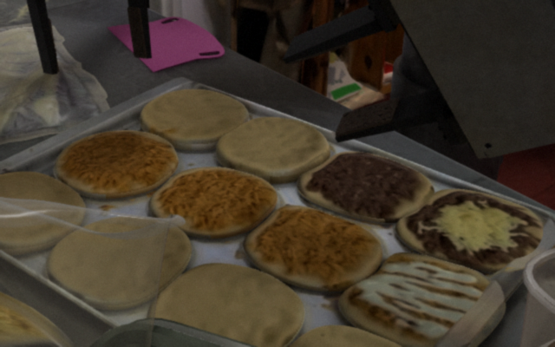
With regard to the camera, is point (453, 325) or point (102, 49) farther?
point (102, 49)

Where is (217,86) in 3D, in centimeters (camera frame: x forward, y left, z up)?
(89.7, 6.4, 9.3)

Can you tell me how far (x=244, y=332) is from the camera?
0.554 meters

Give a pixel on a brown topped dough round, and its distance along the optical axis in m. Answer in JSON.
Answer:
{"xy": [375, 174], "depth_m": 0.720}

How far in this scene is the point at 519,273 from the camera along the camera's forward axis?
613 millimetres

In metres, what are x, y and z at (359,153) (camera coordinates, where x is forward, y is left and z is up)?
(0.752, -0.073, 0.017)

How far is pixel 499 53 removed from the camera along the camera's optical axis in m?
0.490

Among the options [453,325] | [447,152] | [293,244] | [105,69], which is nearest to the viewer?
[453,325]

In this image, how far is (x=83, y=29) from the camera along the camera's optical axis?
102.8cm

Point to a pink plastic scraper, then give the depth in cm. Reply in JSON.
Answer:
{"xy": [166, 41], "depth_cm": 99.3}

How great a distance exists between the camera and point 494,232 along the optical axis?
0.652 meters

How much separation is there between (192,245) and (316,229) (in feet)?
0.314

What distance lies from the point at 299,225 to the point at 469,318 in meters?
0.155

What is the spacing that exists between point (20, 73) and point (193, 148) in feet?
0.793

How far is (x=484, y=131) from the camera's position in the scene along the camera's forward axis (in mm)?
533

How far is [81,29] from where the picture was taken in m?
1.025

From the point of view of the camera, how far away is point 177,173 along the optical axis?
0.725m

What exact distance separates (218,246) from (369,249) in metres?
0.116

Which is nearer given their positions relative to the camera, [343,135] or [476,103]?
[476,103]
